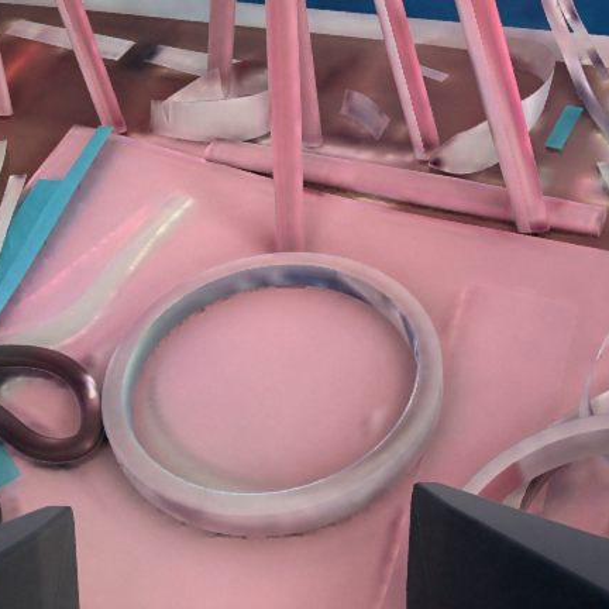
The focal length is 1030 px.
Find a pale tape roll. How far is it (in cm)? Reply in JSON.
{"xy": [354, 480], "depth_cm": 23.8}
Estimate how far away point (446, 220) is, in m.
0.308
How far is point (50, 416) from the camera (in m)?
0.281
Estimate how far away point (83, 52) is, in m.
0.351
